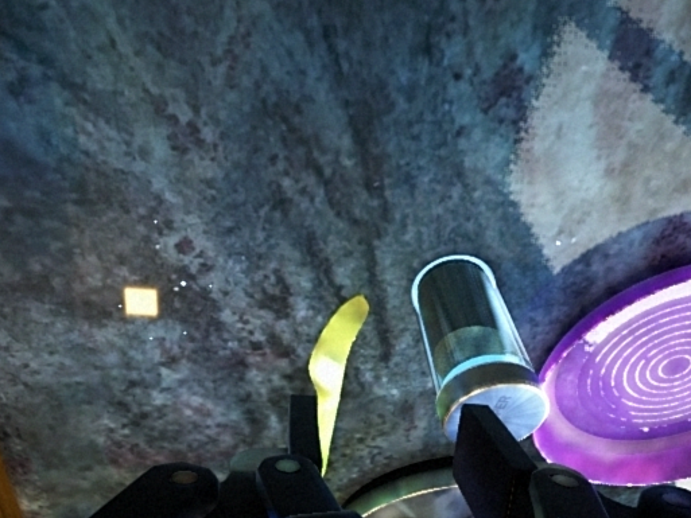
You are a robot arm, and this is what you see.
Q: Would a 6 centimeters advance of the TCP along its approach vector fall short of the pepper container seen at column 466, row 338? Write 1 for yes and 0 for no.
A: 1
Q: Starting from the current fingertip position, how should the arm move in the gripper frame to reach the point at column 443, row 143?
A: 4.5 centimeters right, 7.2 centimeters up, 14.0 centimeters forward.
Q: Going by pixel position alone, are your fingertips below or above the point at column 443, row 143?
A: Below.
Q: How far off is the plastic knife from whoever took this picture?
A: 34.8 centimeters.
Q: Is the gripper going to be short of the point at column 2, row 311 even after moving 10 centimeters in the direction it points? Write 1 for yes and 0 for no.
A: 1
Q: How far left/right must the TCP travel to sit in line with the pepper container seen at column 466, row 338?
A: 5.2 centimeters right.
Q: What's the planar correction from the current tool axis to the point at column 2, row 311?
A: 17.3 centimeters left, 1.3 centimeters down.
